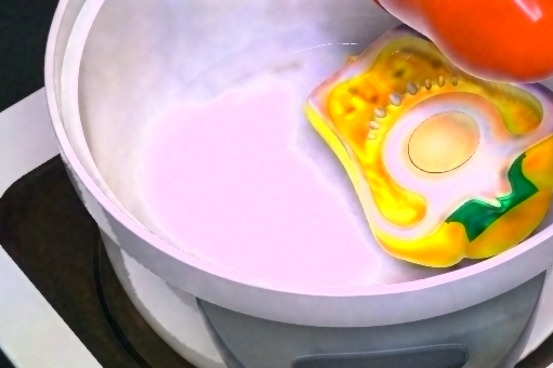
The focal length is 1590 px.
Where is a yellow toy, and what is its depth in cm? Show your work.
Location: (447, 134)
Endpoints: (356, 191), (545, 85)
Apparent span = sqrt((545 - 356)**2 + (191 - 85)**2) = 217 px
True span ~ 4.5 cm
Distance = focal length * true span / apparent span = 1590 * 4.5 / 217 = 33.0 cm
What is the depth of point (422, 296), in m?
0.271
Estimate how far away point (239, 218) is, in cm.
34.9
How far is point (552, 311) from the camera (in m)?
0.308
